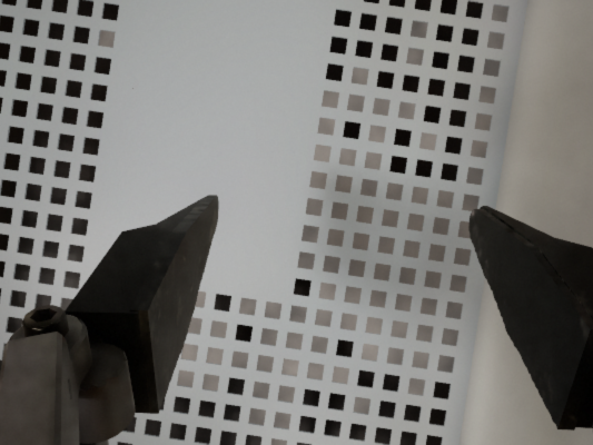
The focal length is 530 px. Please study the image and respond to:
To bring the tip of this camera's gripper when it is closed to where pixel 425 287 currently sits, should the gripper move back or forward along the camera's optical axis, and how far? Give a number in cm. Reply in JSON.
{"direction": "forward", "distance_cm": 7.0}

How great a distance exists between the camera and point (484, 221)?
125mm

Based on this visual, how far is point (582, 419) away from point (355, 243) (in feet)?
0.422

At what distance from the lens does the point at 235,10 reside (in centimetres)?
20.8

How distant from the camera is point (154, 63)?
0.209m

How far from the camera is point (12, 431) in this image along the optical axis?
0.047 m

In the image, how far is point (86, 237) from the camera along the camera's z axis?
211 millimetres

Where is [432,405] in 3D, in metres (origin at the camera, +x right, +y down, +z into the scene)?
(0.054, 0.072, 0.208)

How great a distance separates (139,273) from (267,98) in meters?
0.134

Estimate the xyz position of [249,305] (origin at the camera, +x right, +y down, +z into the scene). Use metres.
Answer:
(-0.019, 0.033, 0.211)

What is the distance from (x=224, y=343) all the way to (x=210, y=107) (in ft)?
0.307

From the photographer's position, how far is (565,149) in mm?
172

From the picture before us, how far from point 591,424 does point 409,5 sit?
169 mm

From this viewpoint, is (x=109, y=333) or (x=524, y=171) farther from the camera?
(x=524, y=171)

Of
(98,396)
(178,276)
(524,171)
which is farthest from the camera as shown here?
(524,171)

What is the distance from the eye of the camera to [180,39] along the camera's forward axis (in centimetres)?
20.9

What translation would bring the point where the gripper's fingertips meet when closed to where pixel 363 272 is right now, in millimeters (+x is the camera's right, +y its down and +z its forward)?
(14, 23, 72)

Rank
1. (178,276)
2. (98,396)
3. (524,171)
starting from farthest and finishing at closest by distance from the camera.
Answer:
(524,171) > (178,276) > (98,396)

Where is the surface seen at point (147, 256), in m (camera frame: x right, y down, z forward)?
(-0.026, 0.006, 0.093)

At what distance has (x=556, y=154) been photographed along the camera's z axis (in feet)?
0.578

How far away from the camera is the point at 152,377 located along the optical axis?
84mm

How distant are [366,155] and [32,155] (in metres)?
0.132

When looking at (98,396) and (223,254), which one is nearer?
(98,396)

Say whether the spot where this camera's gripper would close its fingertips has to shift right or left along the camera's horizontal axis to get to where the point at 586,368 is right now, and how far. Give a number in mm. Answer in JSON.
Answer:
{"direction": "right", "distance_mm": 32}

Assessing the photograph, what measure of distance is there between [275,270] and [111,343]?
5.11 inches

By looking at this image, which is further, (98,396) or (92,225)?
(92,225)

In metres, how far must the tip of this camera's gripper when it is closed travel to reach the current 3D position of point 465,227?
0.089
